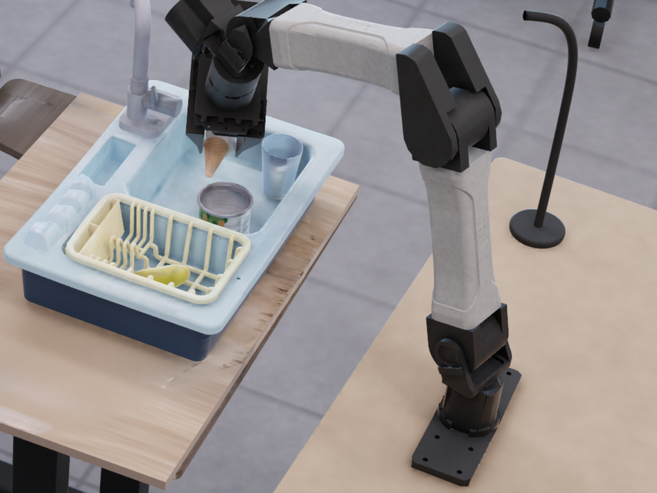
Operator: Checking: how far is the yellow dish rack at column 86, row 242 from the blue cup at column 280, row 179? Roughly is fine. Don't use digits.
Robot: one foot
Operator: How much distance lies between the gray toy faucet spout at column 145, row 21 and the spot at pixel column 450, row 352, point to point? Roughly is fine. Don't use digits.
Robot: two feet
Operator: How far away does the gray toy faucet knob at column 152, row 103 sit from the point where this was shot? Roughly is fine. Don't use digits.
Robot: eight feet
